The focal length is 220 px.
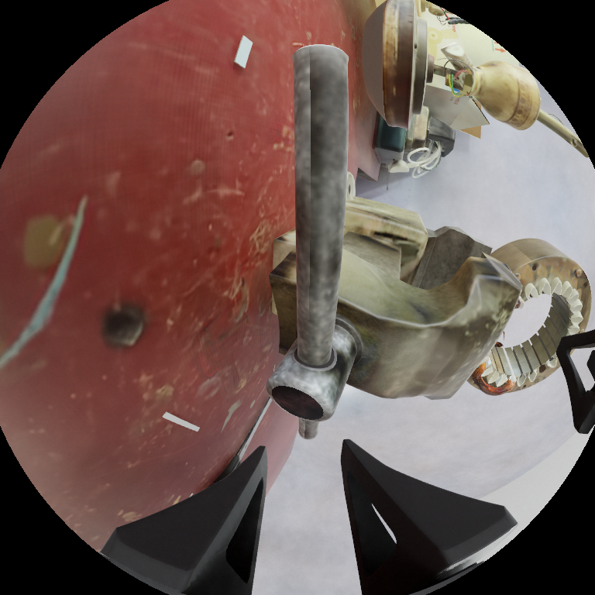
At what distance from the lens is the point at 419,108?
0.604 feet

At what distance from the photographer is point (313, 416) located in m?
0.077

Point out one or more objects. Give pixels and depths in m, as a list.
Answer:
- bench vise [400, 314]: 0.087 m
- fan motor [394, 91]: 0.154 m
- electrical appliance [420, 130]: 0.319 m

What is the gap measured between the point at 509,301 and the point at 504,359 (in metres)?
0.129

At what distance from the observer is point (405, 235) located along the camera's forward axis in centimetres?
16.2

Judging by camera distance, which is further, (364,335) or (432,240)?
(432,240)

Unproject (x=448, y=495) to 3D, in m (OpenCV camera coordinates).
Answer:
(0.035, 0.046, 0.028)

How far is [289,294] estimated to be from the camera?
0.105 m

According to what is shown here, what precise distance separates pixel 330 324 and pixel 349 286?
0.125ft

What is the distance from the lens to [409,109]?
0.563 ft

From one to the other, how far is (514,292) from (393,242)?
0.109m

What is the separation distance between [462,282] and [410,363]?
49 millimetres

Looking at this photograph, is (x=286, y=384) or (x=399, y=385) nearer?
(x=286, y=384)

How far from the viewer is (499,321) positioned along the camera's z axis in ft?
0.266

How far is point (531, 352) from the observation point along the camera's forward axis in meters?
0.126

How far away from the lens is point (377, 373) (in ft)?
0.326

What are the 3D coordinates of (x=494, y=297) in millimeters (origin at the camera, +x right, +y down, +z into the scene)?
(94, 0, 77)

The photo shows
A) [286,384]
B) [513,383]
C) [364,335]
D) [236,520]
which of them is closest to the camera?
[236,520]
